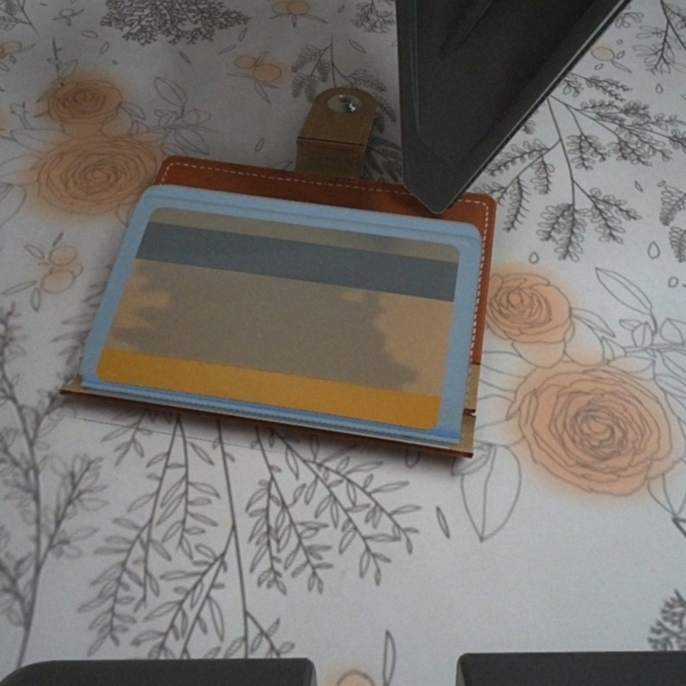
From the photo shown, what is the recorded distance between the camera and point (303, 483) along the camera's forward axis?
0.190 metres

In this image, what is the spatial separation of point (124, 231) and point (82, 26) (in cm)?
12.2

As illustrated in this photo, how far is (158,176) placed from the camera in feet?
0.797

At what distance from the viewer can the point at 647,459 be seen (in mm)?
195

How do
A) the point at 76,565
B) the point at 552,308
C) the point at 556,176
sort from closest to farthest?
the point at 76,565
the point at 552,308
the point at 556,176

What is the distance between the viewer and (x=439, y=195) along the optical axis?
0.645 ft

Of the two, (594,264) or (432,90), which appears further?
(594,264)

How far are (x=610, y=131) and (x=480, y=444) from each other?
0.457ft

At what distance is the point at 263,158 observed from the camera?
265 mm

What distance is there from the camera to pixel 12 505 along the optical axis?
0.186 metres

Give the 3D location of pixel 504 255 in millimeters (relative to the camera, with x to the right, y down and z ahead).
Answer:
(48, -26, 238)

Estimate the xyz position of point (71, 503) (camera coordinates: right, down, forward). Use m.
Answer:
(-0.063, 0.038, 0.186)

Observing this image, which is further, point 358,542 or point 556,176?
point 556,176

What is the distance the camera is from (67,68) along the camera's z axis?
297 millimetres

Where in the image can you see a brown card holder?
[358,306]

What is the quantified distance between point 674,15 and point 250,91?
0.178 meters

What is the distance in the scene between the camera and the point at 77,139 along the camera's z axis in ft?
0.888

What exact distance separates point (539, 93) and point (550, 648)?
0.121 meters
